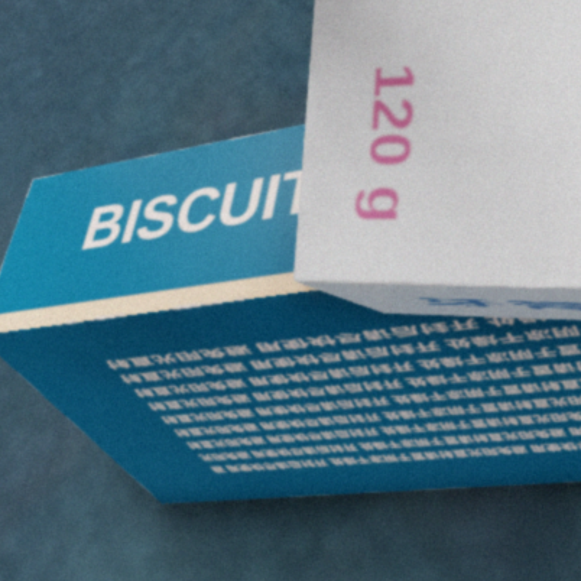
When you look at this photo, can you tell me which of the two, the surface at (85, 233) or the surface at (360, 55), is positioned farther away from the camera that took it? Reply in plain English.

Seen from the camera, of the surface at (85, 233) and the surface at (360, 55) the further one is the surface at (85, 233).

Tell me if the surface at (567, 515) is nearer to the camera than 0.6m. (yes/no)

Yes.

Could you estimate how far the surface at (71, 399) is from the camera? Reply in plain English.

As far as I can tell, the surface at (71, 399) is 0.328m from the camera.

Taking depth into account, what's the distance between the surface at (484, 437) and the surface at (360, 55)? Reply in plain English.

The direct distance between the surface at (484, 437) and the surface at (360, 55) works out to 0.139m.

